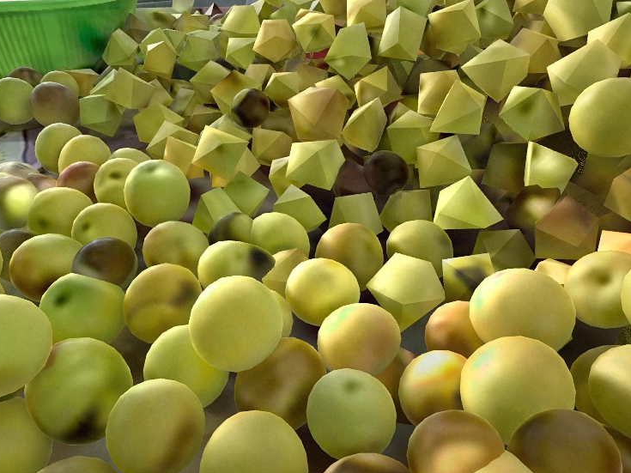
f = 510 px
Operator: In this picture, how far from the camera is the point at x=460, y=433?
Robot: 146 mm
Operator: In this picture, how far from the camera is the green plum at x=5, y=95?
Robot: 443 mm
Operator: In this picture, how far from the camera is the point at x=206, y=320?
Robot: 192 mm
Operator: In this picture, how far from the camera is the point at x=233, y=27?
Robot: 476 mm
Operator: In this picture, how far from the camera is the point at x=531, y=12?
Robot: 386 mm
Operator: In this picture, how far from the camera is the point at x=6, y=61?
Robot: 489 mm
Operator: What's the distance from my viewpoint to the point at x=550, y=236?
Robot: 277 mm
